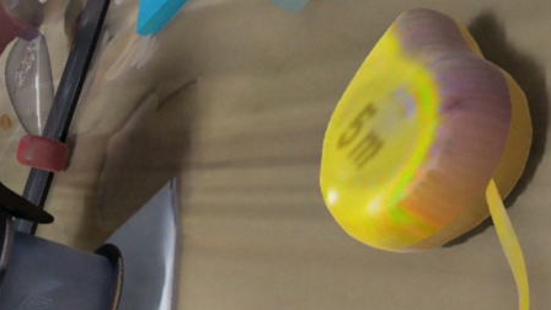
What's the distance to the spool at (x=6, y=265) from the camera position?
around 44.2 cm
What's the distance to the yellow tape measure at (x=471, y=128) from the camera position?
around 28.3 cm
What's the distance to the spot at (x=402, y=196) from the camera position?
around 29.0 cm
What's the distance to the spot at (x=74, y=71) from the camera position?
around 73.1 cm
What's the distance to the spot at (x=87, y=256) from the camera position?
around 48.3 cm
